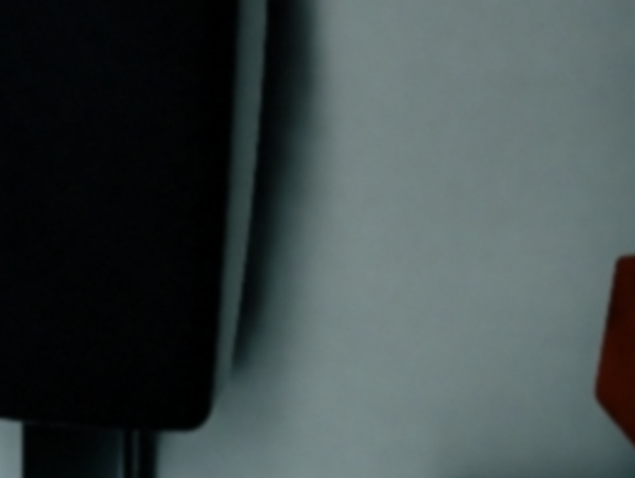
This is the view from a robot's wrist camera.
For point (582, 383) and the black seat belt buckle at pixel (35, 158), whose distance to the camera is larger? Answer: point (582, 383)
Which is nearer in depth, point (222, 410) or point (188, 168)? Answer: point (188, 168)
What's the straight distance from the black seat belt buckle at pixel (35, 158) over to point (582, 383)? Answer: 8.5 centimetres
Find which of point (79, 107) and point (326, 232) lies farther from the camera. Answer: point (326, 232)
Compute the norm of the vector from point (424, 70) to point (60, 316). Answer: 6.3 centimetres
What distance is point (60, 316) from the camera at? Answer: 10.6 centimetres
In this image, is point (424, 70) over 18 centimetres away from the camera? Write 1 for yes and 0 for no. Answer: 0
